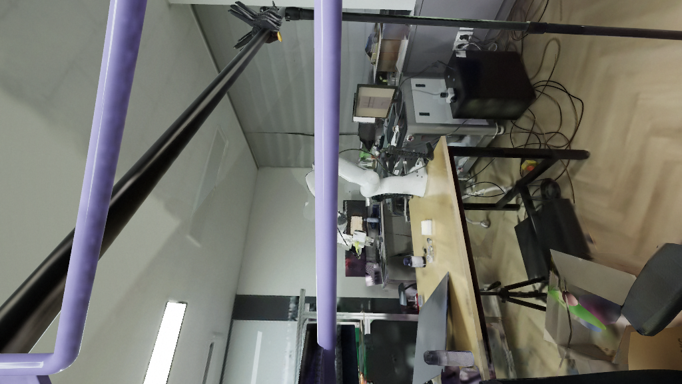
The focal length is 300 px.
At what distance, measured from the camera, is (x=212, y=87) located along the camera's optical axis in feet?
1.167

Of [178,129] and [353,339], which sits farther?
[178,129]

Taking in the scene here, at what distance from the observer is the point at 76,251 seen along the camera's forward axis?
0.089 m

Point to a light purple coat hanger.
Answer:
(92, 213)

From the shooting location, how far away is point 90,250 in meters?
0.091

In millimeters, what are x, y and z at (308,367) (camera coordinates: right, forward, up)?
(-11, 97, -57)

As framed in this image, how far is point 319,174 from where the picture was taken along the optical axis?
8.4cm

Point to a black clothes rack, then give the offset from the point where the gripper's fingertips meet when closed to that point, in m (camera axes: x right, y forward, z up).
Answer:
[154,168], offset (-0.140, 0.111, 0.079)

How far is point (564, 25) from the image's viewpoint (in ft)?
2.809

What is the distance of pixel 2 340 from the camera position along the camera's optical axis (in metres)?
0.125

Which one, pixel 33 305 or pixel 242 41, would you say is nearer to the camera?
pixel 33 305

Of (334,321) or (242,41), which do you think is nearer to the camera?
(334,321)

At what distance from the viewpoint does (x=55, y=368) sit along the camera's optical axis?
0.103m

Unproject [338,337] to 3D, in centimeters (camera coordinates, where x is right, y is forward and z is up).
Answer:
(-0.1, 10.9, -5.3)

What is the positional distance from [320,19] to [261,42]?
568mm

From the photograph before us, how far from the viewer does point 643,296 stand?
672mm

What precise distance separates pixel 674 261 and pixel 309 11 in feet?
3.396

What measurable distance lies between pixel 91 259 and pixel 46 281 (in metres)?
0.089
